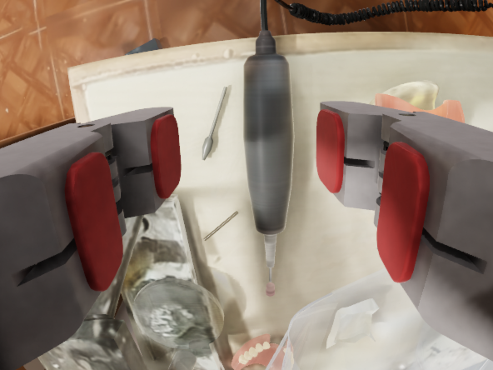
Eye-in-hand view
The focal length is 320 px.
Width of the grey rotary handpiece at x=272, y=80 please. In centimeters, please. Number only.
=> 2.8
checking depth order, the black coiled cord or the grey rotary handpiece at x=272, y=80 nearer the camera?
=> grey rotary handpiece
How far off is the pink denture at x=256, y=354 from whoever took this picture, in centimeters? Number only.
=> 23.4
